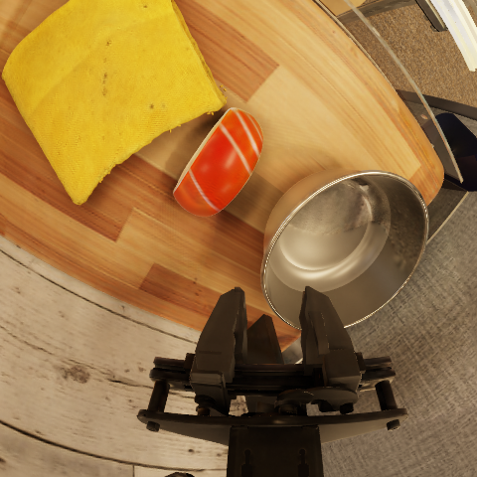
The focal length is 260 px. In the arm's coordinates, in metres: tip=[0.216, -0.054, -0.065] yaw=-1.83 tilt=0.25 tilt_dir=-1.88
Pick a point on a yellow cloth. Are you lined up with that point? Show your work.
Yellow cloth: pixel (129, 64)
Spot straight below the gripper: (266, 286)
Error right in the image ~ -0.060 m
Error up in the image ~ 0.118 m
Image right, in the arm's axes = (cos(yaw), sin(yaw)) = (cos(-1.83), sin(-1.83)) = (-0.256, -0.967)
Image up, in the arm's axes = (-sin(yaw), cos(yaw)) = (0.967, -0.256)
Move = error right * image right + error up * image up = -0.060 * (-0.256, -0.967) + 0.118 * (0.967, -0.256) = (0.129, 0.028) m
Goal = tip + move = (0.216, -0.054) + (0.129, 0.028) = (0.345, -0.026) m
Length of the move = sqrt(0.129**2 + 0.028**2) = 0.132 m
Lined up (within 0.02 m)? 0.132 >= 0.02, so no
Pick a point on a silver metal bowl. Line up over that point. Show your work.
Silver metal bowl: pixel (355, 233)
Spot straight below the gripper: (266, 286)
Error right in the image ~ 0.083 m
Error up in the image ~ -0.005 m, ignoring height (the point only appears above the landing spot because of the viewpoint)
Image right, in the arm's axes = (cos(yaw), sin(yaw)) = (cos(-1.83), sin(-1.83)) = (-0.256, -0.967)
Image up, in the arm's axes = (-sin(yaw), cos(yaw)) = (0.967, -0.256)
Move = error right * image right + error up * image up = 0.083 * (-0.256, -0.967) + (-0.005) * (0.967, -0.256) = (-0.026, -0.079) m
Goal = tip + move = (0.216, -0.054) + (-0.026, -0.079) = (0.190, -0.133) m
Length of the move = sqrt((-0.026)**2 + (-0.079)**2) = 0.083 m
Lined up already (within 0.02 m)? 0.083 >= 0.02, so no
